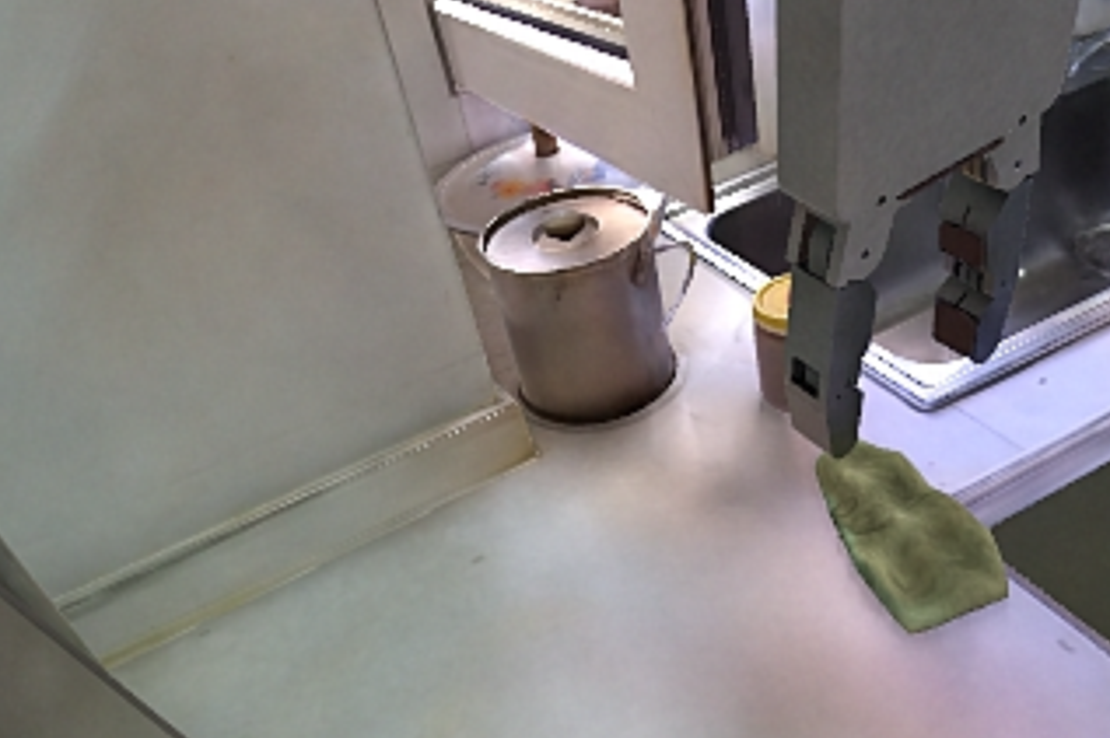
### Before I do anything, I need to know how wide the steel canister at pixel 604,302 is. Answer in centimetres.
15.0 cm

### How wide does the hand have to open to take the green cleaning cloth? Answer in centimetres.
7.5 cm

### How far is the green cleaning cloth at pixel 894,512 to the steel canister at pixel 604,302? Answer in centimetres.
25.0 cm

